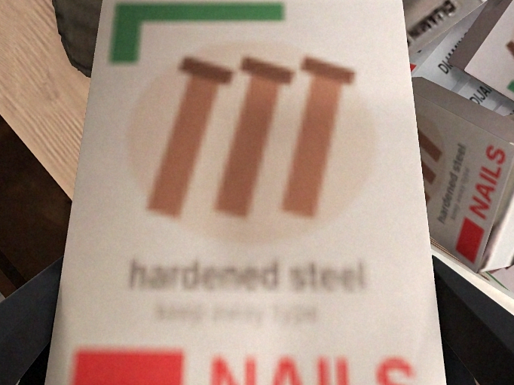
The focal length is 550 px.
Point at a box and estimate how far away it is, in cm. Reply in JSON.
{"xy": [292, 254], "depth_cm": 10.1}
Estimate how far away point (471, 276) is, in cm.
25.2
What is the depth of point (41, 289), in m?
0.095
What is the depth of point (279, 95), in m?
0.113
